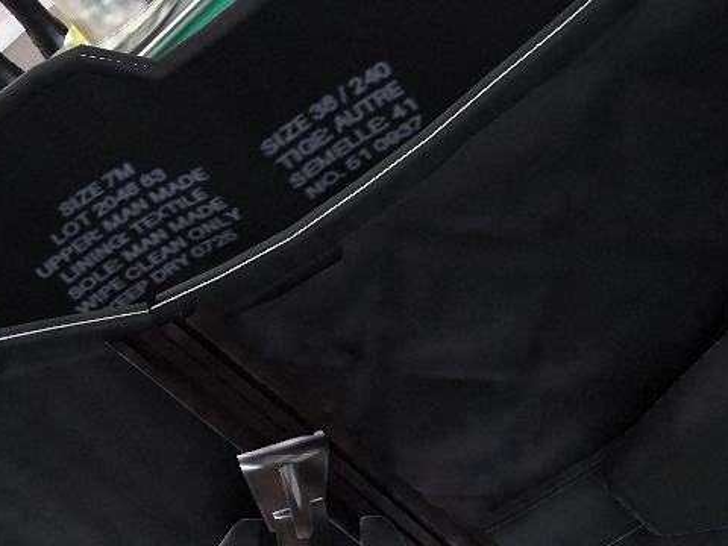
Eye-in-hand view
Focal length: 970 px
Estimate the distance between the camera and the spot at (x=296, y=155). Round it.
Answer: The spot at (x=296, y=155) sits about 5 inches away.
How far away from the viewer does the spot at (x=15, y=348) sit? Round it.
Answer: Depth: 3 inches.
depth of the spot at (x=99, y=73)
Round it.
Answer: Close to 5 inches.
